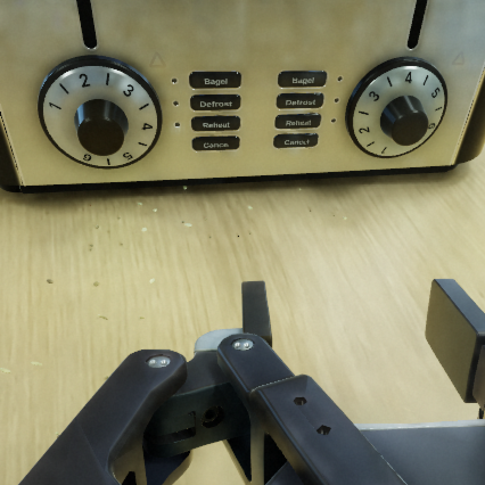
Q1. Is the spot at (9, 105) left or right of the robot hand? Format: JSON
A1. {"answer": "left"}

Q2. In this wrist-cam shot, should you move up or down to point straight at the spot at (457, 156)? Format: JSON
A2. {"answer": "up"}

Q3. I want to know the distance between the gripper fingertips and the spot at (191, 319). Report lengths in centimetres. Format: JSON
A3. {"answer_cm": 7.8}

Q4. Relative to the TCP, is the spot at (457, 156) off to the right? Format: JSON
A4. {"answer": true}

